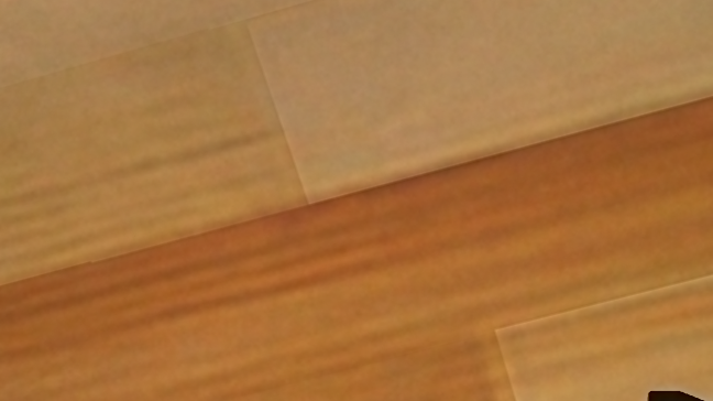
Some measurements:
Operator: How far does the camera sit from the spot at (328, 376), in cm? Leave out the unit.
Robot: 26.1
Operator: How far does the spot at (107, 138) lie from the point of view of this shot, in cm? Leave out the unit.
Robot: 24.0
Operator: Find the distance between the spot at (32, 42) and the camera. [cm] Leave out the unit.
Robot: 23.3
